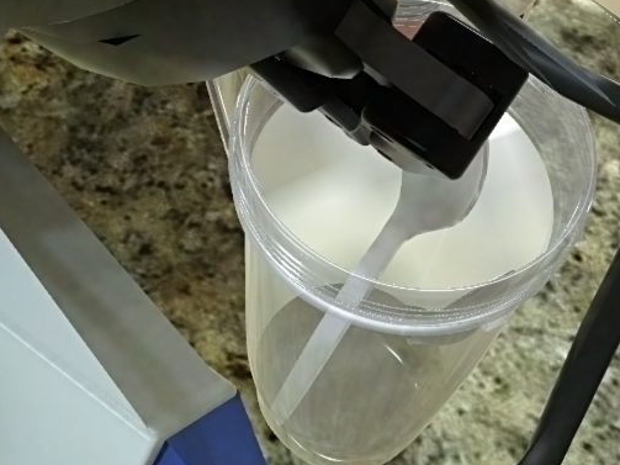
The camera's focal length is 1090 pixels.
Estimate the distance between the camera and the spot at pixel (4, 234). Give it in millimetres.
Seen from the camera, the spot at pixel (4, 234) lies at a depth of 138 millimeters.
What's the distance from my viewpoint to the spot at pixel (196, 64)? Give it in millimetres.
The distance from the camera to the spot at pixel (196, 64) is 188 millimeters.
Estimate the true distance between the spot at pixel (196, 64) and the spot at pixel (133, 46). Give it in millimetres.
Going straight from the spot at pixel (196, 64) to the spot at pixel (133, 46) covers 18 millimeters.
